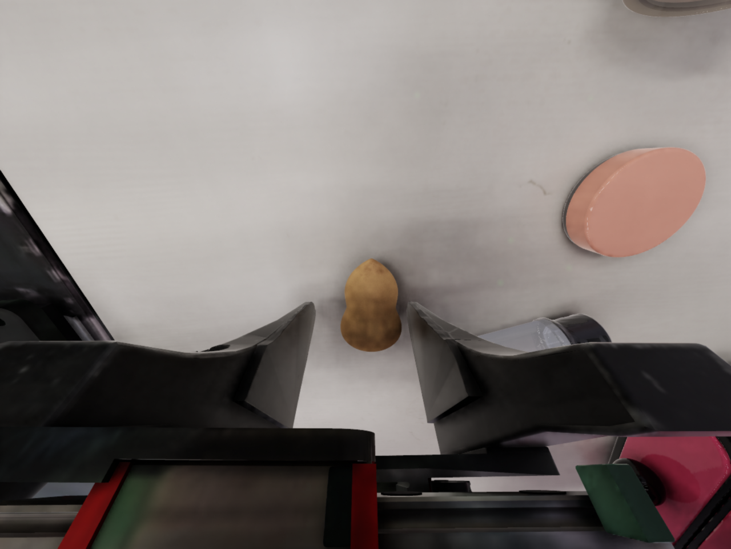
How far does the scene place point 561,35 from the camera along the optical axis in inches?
4.05

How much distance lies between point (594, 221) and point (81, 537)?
0.19m

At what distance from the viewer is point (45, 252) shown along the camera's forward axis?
0.485 feet

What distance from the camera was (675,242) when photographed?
0.470 feet

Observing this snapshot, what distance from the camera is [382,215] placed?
0.452ft

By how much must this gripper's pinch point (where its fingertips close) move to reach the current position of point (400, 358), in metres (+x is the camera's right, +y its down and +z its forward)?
(0.033, 0.054, 0.043)

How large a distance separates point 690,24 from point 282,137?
195mm

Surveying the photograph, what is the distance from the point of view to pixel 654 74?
10.8cm

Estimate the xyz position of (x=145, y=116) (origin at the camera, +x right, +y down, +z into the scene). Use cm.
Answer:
(-11.5, -8.2, 11.8)

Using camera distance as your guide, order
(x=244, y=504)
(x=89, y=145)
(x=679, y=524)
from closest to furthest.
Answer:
(x=244, y=504), (x=89, y=145), (x=679, y=524)

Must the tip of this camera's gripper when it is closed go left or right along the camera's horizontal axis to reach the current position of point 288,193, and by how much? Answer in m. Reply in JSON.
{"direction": "left", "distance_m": 0.042}

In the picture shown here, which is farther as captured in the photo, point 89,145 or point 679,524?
point 679,524

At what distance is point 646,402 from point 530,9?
155mm

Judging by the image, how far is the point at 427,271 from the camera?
154 millimetres

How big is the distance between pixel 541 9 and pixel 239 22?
0.443ft

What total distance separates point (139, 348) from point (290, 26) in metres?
0.14

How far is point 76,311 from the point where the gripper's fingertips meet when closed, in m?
0.21

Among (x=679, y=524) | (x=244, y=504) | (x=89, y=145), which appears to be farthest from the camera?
(x=679, y=524)

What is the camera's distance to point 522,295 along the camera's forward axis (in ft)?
0.53

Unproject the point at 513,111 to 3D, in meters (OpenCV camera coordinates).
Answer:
(0.076, -0.083, 0.115)

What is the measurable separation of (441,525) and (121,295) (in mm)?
232

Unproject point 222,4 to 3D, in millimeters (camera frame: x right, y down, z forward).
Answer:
(-63, -119, 100)

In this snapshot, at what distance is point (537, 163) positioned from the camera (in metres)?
0.12

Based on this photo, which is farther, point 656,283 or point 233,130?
point 656,283

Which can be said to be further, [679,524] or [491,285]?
[679,524]

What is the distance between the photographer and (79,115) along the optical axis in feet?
0.39

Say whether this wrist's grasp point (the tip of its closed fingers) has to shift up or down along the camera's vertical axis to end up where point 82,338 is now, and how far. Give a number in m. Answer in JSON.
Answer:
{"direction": "down", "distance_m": 0.033}
